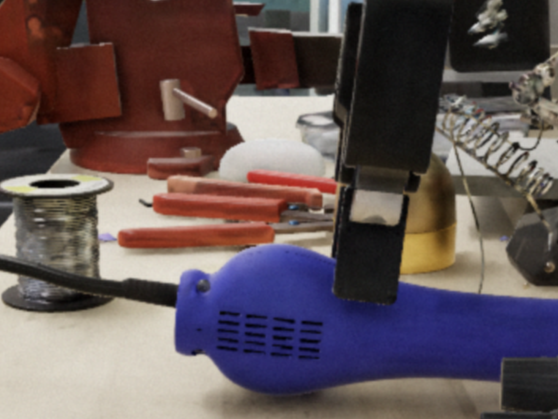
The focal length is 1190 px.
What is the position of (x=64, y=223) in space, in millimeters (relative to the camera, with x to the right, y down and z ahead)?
(-98, 7, 543)

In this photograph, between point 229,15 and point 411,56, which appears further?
point 229,15

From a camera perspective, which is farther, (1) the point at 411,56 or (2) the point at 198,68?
(2) the point at 198,68

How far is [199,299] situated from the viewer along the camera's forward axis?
42.6 cm

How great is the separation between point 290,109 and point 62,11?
1.379 ft

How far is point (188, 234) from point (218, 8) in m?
0.290

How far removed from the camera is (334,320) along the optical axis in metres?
0.420

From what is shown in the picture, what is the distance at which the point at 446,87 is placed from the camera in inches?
44.23

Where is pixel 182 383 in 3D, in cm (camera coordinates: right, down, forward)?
(-3.7, 6.7, 45.7)

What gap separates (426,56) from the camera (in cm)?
36.8

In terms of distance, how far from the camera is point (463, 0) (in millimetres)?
1119

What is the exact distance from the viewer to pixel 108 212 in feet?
2.486

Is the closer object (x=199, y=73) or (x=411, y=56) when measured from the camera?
(x=411, y=56)

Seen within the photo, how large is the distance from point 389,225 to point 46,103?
1.765 ft

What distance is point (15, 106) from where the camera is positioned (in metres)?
0.864

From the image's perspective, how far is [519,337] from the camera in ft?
1.387

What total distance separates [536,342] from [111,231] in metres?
0.344
